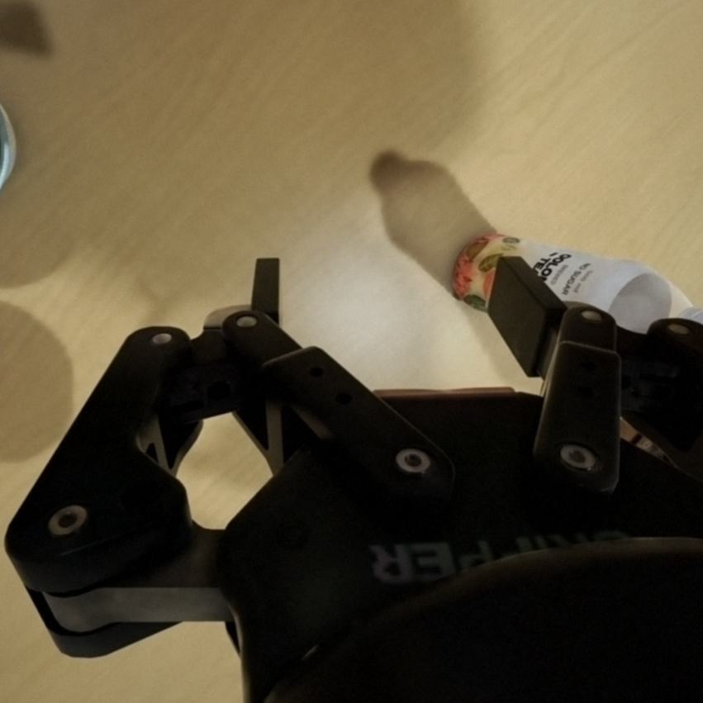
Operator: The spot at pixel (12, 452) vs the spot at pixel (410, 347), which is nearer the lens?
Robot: The spot at pixel (12, 452).
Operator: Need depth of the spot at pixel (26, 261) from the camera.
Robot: 0.303 m.
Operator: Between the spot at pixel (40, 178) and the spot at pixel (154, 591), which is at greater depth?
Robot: The spot at pixel (40, 178).
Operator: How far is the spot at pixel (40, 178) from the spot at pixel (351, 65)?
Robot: 0.216 m.
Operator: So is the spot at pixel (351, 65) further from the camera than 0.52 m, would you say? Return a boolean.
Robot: False
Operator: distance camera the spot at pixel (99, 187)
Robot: 0.306 m.
